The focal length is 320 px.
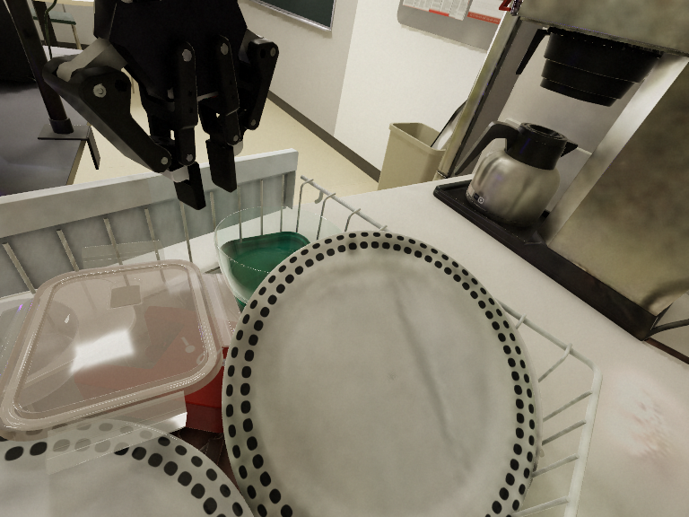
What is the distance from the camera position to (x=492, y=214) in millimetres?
657

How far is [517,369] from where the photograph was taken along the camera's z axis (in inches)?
11.50

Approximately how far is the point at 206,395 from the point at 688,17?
25.35 inches

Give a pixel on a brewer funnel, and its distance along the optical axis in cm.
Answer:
(582, 64), 48.1 cm

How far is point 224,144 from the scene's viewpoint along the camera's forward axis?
0.229 metres

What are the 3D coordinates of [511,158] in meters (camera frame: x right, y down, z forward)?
(0.325, -0.194, 0.623)

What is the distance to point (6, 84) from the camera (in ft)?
2.644

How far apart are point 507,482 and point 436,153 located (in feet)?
5.747

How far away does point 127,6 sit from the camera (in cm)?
13.9

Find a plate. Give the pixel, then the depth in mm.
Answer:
(536, 388), 289 mm

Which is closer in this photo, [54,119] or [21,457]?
[21,457]

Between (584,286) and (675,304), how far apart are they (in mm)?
220

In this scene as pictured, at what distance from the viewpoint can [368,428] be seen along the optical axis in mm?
244

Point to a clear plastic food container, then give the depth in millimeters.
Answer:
[115, 391], 207 millimeters

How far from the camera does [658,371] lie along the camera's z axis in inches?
17.33

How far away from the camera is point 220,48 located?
0.179 m

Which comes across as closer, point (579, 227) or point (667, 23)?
point (667, 23)

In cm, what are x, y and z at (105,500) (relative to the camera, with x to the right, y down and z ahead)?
(-13.4, 13.5, 17.9)

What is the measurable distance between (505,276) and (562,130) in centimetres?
43.1

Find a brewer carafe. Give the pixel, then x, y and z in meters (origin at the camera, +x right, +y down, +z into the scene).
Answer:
(519, 165), at (0.333, -0.176, 0.609)
